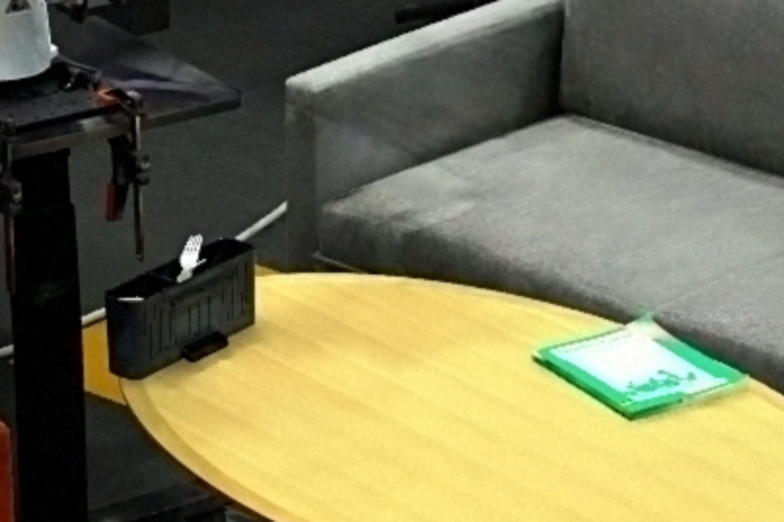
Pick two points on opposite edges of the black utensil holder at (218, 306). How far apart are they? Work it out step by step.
True size ≈ 13.7 cm
Edge pixels: (162, 265), (204, 358)
Size in pixels = √((204 - 162)² + (358 - 265)²) = 102 px
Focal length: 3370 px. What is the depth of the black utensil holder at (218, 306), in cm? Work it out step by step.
Distance = focal length · true size / size in pixels = 3370 · 13.7 / 102 = 452.6 cm
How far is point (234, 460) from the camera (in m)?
4.244
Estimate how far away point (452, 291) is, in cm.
474.4
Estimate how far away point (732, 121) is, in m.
5.526
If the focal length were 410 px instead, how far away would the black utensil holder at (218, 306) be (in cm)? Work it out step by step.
Distance = focal length · true size / size in pixels = 410 · 13.7 / 102 = 55.1 cm
